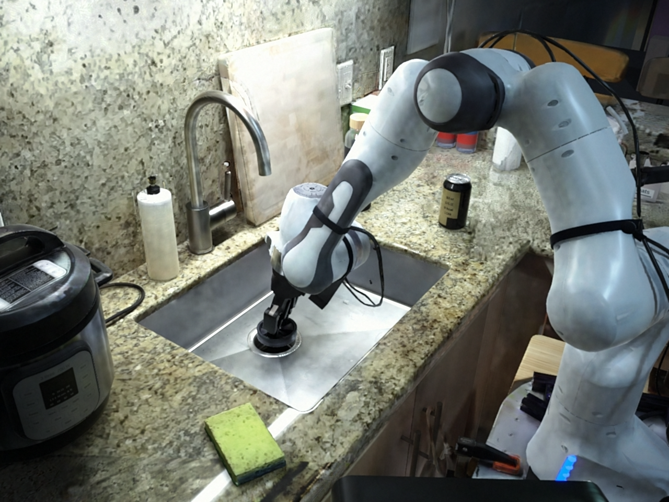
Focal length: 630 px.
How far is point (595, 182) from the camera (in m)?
0.75
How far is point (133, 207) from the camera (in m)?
1.21
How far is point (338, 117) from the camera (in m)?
1.61
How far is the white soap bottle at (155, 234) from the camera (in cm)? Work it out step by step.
True size ≈ 6.0 cm
Edges: (142, 236), (174, 232)
Size in the image = √((174 - 142)² + (236 - 232)²) = 32 px
Distance from the camera = focal length × true size / size in the image = 630 × 6.0 / 32 = 118.1 cm
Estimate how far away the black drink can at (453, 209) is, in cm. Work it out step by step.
True size ≈ 13.3 cm
Edges: (450, 231), (459, 173)
Size in the image = √((459 - 450)² + (231 - 173)²) = 59 px
Distance from the camera = focal length × true size / size in the image = 630 × 13.3 / 59 = 142.0 cm
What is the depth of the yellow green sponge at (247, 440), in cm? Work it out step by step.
True size ≈ 7.6 cm
Edges: (219, 456), (268, 430)
Size in the image = √((268 - 219)² + (456 - 430)²) = 55 px
Distance from the camera = focal length × true size / size in the image = 630 × 7.6 / 55 = 87.1 cm
